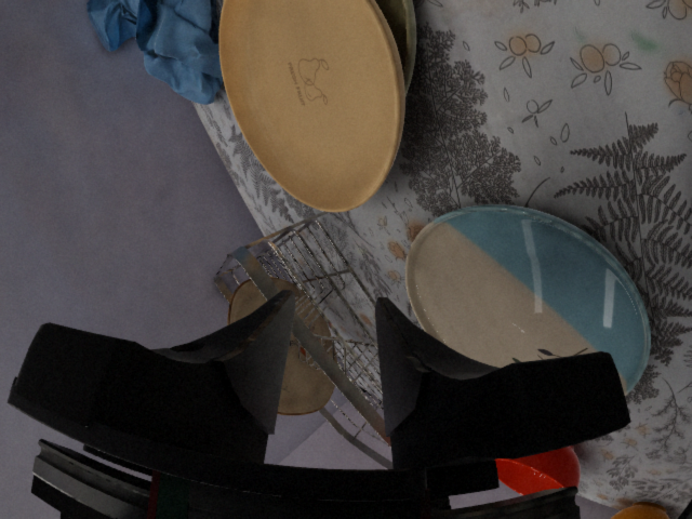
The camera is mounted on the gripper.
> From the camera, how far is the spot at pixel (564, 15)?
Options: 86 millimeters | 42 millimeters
86 millimeters
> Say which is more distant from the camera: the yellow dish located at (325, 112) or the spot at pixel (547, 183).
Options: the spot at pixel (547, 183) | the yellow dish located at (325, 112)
the yellow dish located at (325, 112)
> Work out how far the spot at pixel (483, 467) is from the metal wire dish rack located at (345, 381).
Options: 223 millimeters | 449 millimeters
223 millimeters
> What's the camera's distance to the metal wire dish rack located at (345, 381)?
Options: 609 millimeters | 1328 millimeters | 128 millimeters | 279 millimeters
279 millimeters
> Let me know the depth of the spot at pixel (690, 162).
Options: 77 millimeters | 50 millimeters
77 millimeters
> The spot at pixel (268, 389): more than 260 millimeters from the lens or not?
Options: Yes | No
No
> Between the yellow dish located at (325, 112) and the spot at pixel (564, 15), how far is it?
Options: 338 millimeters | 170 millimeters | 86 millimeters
170 millimeters
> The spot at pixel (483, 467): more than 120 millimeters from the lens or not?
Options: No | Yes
No
